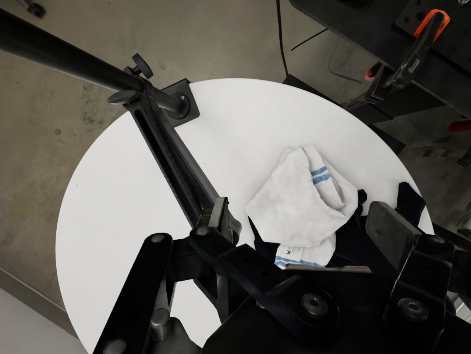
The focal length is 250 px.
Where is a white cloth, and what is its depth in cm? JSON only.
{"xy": [301, 206], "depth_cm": 47.5}
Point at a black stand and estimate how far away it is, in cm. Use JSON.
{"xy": [30, 39], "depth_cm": 19.1}
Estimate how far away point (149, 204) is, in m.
0.595
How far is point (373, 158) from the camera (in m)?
0.521
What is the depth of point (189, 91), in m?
0.543
